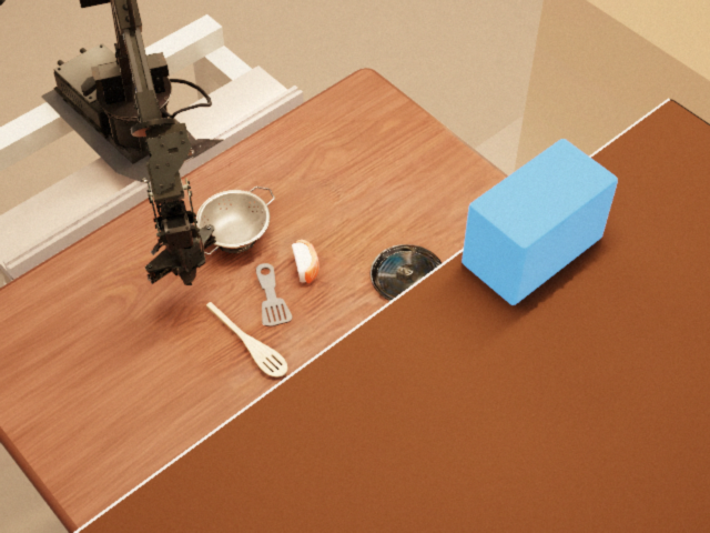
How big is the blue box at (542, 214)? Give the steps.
True size ≈ 19.6 cm
Edge pixels: (471, 270), (603, 167)
Size in the image = √((603 − 471)² + (270 − 167)²) = 167 px
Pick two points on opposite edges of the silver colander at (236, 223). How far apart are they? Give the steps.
True size ≈ 8.6 cm
Edge pixels: (232, 190), (241, 253)
Size in the image = √((241 − 232)² + (253 − 190)²) = 64 px
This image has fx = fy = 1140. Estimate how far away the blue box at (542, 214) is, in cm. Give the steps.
Depth = focal length × true size ÷ size in the image = 1140 × 19.6 ÷ 167 = 133.8 cm
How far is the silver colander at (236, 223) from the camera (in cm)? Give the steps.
Depth = focal length × true size ÷ size in the image = 1140 × 8.6 ÷ 64 = 153.2 cm
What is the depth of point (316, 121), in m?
1.667
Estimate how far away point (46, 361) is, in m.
1.415
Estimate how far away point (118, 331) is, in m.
1.442
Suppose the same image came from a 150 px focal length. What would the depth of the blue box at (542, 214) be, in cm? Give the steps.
Depth = focal length × true size ÷ size in the image = 150 × 19.6 ÷ 167 = 17.6 cm
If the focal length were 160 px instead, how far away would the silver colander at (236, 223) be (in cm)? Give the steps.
Depth = focal length × true size ÷ size in the image = 160 × 8.6 ÷ 64 = 21.5 cm
